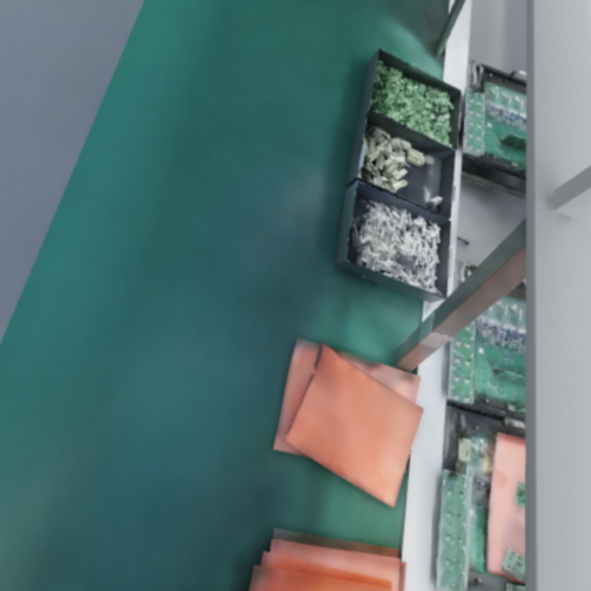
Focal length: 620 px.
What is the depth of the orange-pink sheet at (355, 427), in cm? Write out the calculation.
Actual span ≈ 16.9 cm
Edge pixels: (329, 469), (383, 384)
Apparent span = √((383 - 329)² + (469 - 384)²) = 101 px
Distance = focal length · actual span / apparent span = 620 · 16.9 / 101 = 103.7 cm
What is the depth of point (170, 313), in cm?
95.6
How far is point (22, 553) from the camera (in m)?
0.78
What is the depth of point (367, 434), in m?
0.99
